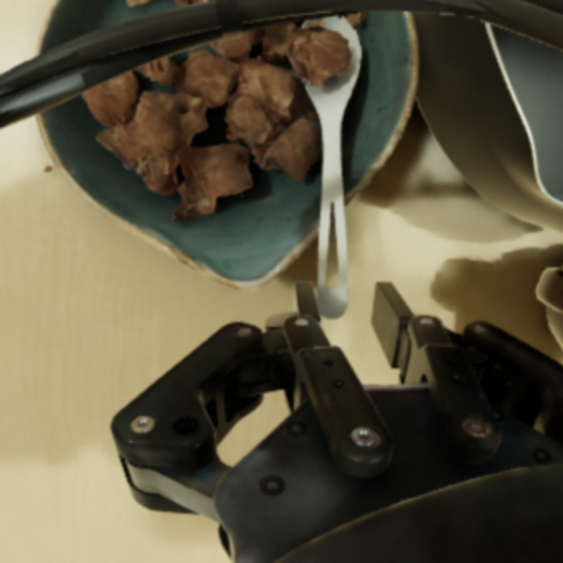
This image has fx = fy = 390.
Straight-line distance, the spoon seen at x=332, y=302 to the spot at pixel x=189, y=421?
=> 0.098 m.
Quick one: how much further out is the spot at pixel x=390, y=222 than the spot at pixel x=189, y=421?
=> 0.127 m.
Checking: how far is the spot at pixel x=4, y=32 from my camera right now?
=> 0.164 m.
